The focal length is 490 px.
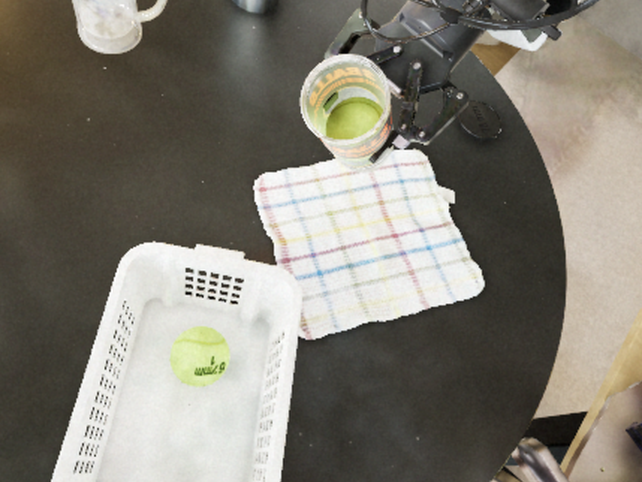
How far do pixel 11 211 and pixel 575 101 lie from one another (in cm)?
214.3

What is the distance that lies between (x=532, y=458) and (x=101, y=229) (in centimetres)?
61.6

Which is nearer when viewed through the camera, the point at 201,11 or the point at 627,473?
the point at 627,473

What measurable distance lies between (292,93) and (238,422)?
50.1cm

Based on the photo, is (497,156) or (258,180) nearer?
(258,180)

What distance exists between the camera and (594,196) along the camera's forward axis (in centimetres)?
187.9

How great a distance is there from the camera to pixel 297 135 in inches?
29.49

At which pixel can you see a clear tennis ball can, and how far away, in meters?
[353,69], 0.437 meters

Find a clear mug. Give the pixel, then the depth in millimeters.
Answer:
(120, 29), 702 millimeters

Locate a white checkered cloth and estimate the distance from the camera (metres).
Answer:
[380,274], 0.675 metres

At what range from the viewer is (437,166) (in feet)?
2.58

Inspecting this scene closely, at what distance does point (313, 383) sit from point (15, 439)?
1.085 ft

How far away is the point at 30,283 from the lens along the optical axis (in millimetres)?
570

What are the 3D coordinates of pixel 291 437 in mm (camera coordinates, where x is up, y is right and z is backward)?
(-228, -36, -569)

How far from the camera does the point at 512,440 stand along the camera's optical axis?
0.63 metres

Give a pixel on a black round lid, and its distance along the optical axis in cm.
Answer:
(482, 119), 84.0 cm

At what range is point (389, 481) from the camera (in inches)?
22.67

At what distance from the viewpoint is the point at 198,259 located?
51.1cm

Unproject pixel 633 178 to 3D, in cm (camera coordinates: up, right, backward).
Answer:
(24.3, 121.3, -196.4)

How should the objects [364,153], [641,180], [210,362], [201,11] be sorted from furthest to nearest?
[641,180] → [201,11] → [210,362] → [364,153]

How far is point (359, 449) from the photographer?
0.58 meters
